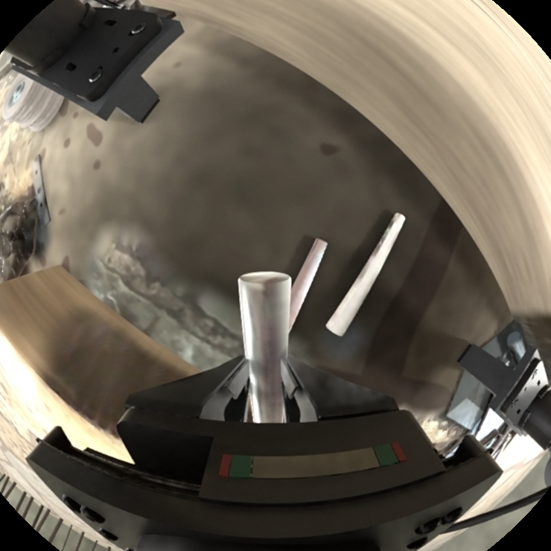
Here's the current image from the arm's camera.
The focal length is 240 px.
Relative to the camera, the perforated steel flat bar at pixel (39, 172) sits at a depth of 22.7 cm.
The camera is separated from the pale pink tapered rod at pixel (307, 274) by 25.6 cm.
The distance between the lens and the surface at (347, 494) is 2.6 cm.
